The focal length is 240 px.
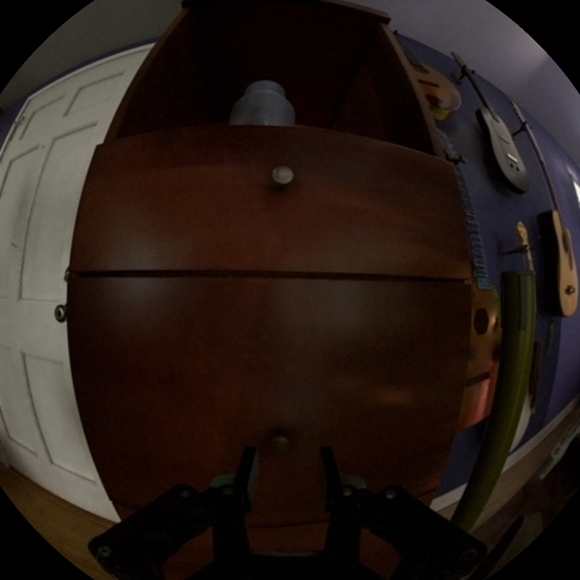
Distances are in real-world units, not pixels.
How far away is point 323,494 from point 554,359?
170.2 centimetres

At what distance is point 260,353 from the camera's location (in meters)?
0.154

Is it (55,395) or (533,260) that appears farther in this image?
(533,260)

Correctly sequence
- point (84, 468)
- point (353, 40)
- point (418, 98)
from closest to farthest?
point (418, 98), point (353, 40), point (84, 468)

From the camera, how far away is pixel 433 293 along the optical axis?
17.2cm

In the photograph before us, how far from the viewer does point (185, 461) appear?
0.468 ft

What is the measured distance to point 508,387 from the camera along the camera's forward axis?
25.3 centimetres

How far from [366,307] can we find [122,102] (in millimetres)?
326

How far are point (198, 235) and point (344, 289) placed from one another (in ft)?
0.349

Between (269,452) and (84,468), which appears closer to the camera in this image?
(269,452)

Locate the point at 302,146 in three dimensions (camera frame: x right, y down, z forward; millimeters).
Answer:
(10, -112, 165)

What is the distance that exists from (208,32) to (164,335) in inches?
20.99

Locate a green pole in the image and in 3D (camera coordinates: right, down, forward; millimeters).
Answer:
(502,425), at (356, 226, 245)

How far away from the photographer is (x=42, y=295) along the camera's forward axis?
500 mm

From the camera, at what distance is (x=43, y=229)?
505mm

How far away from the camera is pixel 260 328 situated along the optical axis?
15.5 centimetres

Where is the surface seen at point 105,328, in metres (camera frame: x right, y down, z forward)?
(-0.137, 0.028, 0.141)

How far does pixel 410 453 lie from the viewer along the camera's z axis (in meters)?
0.164
